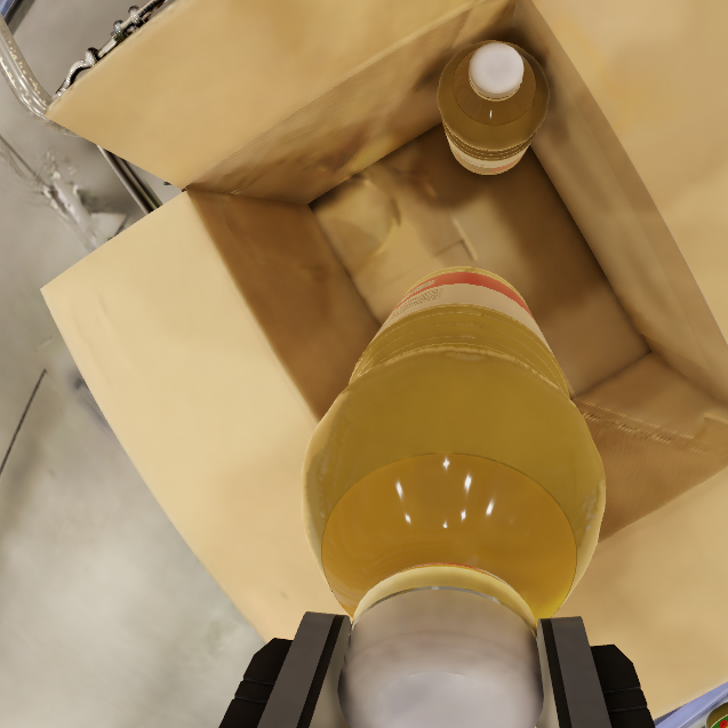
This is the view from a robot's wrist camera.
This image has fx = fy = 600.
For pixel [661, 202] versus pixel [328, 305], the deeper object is pixel [328, 305].
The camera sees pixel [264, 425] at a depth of 357mm.
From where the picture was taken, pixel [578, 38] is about 269mm away.
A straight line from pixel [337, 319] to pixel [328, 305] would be 14mm long.
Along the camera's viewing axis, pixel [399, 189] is 580mm out.
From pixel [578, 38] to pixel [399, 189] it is 321mm.
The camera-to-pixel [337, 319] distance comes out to 499mm.
